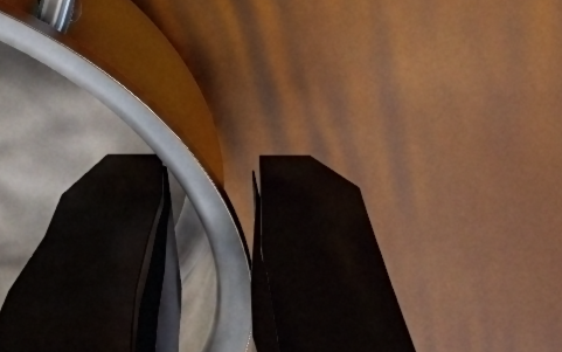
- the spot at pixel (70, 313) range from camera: 90 millimetres.
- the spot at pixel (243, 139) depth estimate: 137 millimetres.
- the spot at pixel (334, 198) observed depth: 105 millimetres.
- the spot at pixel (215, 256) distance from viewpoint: 110 millimetres.
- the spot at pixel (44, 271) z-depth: 94 millimetres.
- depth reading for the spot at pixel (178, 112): 110 millimetres.
